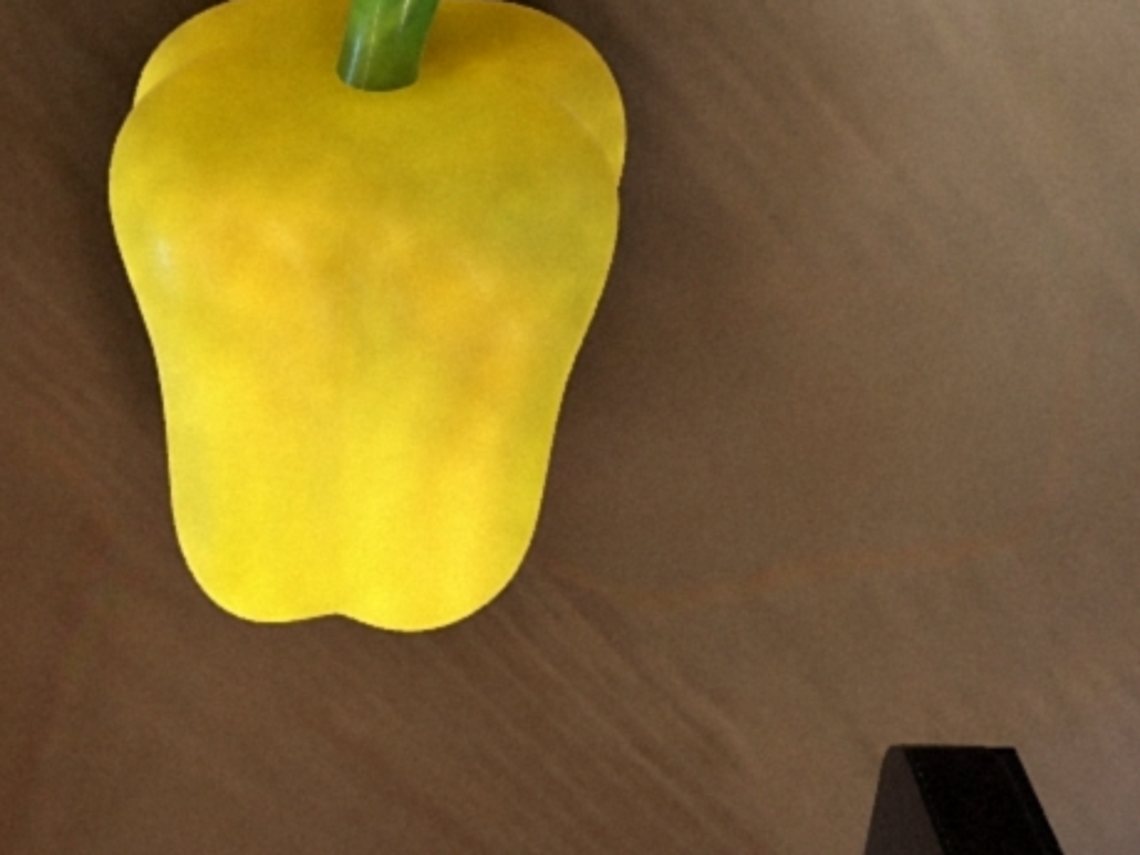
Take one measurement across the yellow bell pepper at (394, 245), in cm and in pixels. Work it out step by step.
Actual size ≈ 4.1 cm
Edge pixels: (138, 299), (617, 200)
Size in the image = √((617 - 138)² + (299 - 200)²) = 489 px
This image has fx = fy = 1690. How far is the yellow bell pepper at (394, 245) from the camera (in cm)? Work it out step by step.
Distance = focal length · actual size / size in the image = 1690 · 4.1 / 489 = 14.2 cm
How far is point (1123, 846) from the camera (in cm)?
23.4
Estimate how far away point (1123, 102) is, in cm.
17.4
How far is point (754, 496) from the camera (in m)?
0.202
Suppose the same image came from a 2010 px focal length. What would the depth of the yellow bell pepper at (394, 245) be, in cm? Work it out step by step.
Distance = focal length · actual size / size in the image = 2010 · 4.1 / 489 = 16.9 cm
